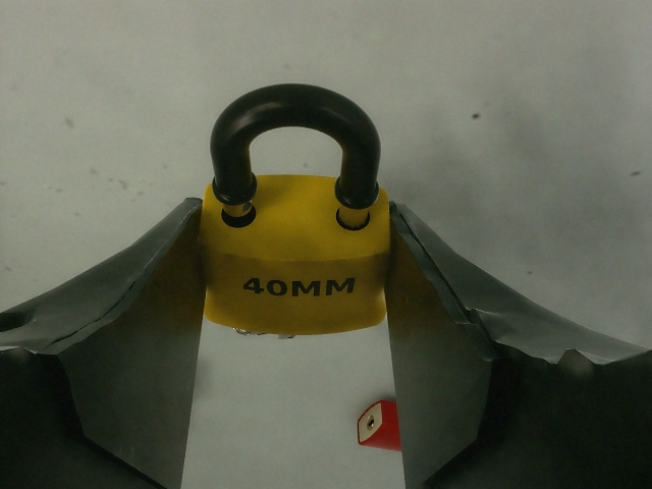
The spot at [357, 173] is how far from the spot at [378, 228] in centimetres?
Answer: 2.1cm
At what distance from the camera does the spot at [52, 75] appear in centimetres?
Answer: 17.1cm
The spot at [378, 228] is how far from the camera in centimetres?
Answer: 13.4cm
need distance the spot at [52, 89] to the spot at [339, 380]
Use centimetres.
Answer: 20.7cm
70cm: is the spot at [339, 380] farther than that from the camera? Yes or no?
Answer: no
